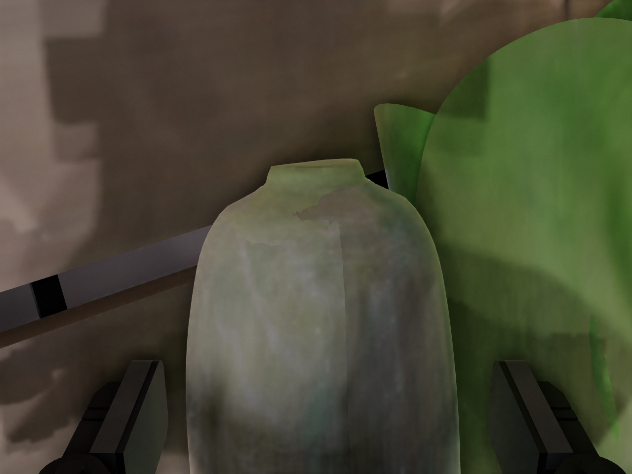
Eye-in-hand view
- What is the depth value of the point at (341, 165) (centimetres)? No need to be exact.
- 16 centimetres.
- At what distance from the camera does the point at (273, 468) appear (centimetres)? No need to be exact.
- 14 centimetres.
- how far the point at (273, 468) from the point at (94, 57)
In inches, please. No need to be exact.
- 4 inches.
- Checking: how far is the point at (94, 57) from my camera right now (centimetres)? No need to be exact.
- 16 centimetres.
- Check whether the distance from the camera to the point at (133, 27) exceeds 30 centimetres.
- No.
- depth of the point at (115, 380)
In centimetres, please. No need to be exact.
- 18 centimetres.
